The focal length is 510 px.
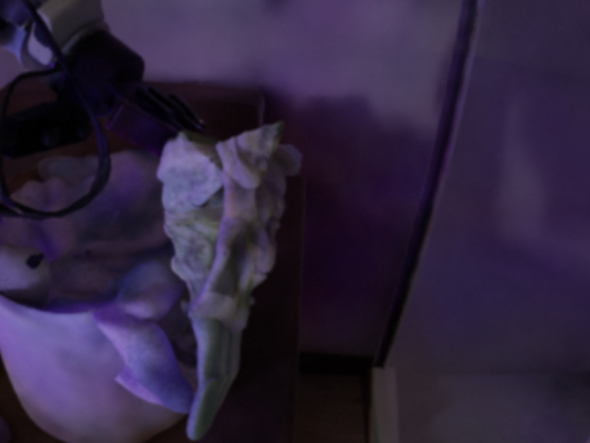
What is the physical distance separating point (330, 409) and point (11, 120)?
1192 millimetres

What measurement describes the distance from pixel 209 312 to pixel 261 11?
715 mm

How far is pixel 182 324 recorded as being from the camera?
59.3 cm

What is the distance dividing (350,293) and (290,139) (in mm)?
454

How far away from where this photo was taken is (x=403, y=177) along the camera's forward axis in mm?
1114

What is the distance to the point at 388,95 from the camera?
101.2 cm

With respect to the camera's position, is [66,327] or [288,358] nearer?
[66,327]

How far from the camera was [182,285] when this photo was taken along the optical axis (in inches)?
21.58

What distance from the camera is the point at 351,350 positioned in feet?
4.643

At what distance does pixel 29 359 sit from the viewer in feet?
1.769

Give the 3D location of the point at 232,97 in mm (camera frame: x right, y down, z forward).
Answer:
(-118, -236, 941)

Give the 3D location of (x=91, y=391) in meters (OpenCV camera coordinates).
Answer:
(-0.246, 0.212, 0.563)

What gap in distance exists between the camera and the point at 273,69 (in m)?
0.989

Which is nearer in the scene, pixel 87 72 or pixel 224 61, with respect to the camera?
pixel 87 72

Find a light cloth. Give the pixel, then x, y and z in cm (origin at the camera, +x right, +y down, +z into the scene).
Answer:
(204, 224), at (-8.4, 0.3, 46.7)

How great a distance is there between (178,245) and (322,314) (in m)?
0.917

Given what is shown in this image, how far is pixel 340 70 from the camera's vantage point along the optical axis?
3.239 ft

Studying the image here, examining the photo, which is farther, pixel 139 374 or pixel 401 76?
pixel 401 76
